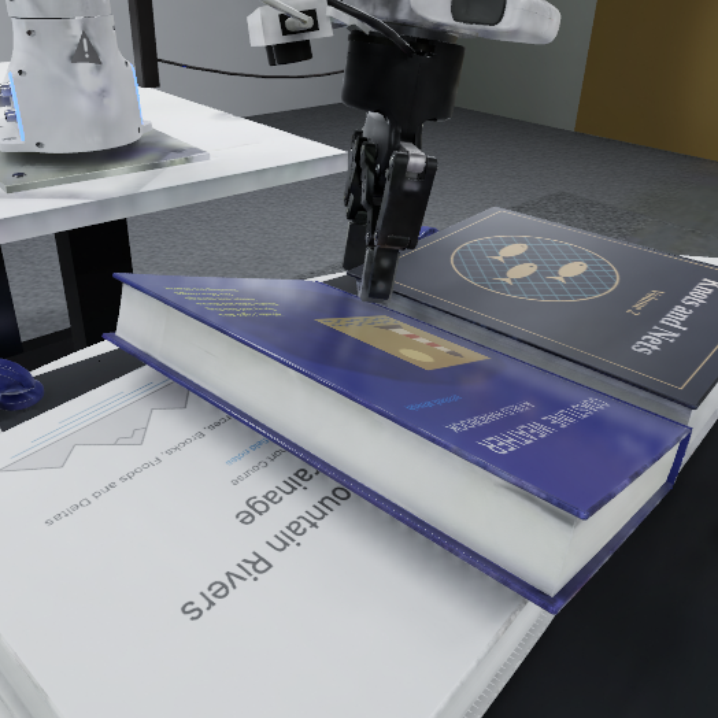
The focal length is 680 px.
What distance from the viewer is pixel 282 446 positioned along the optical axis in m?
0.29

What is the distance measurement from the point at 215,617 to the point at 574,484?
135 mm

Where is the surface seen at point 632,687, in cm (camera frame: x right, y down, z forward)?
(10.4, 12.5, 28.4)

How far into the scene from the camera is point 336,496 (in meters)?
0.30

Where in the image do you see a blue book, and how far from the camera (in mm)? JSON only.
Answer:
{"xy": [526, 461], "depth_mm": 254}

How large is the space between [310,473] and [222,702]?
10.9 cm

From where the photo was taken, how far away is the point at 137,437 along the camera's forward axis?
0.33 metres

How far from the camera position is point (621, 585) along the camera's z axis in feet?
1.07

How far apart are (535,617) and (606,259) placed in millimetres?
311

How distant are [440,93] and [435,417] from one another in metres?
0.23

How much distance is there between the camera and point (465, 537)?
0.832ft

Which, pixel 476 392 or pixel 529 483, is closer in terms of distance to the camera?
pixel 529 483

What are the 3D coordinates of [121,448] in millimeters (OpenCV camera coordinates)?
(-115, 42, 324)

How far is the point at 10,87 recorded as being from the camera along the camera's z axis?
2.372 feet

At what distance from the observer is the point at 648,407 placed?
1.280 ft

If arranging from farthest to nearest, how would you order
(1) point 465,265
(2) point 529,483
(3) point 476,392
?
1. (1) point 465,265
2. (3) point 476,392
3. (2) point 529,483

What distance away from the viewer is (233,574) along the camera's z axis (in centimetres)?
26.6
